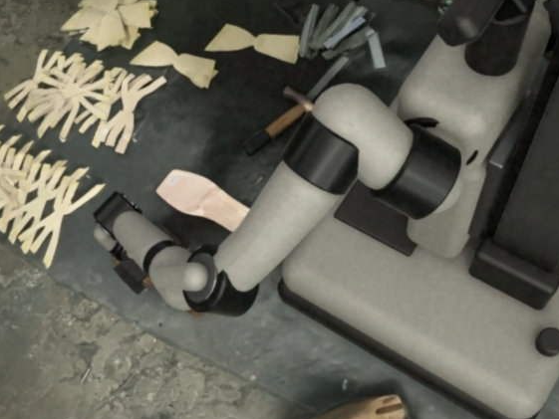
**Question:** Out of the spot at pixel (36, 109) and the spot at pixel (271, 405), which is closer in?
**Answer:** The spot at pixel (271, 405).

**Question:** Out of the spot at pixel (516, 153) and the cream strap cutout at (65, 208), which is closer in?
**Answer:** The spot at pixel (516, 153).

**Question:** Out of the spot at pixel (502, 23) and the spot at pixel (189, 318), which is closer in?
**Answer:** The spot at pixel (502, 23).

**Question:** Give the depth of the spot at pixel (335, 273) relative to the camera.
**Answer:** Roughly 4.0 feet.

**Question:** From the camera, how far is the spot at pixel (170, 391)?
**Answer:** Roughly 4.4 feet.

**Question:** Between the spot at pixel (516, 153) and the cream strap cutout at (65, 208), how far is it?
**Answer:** Roughly 3.2 feet.

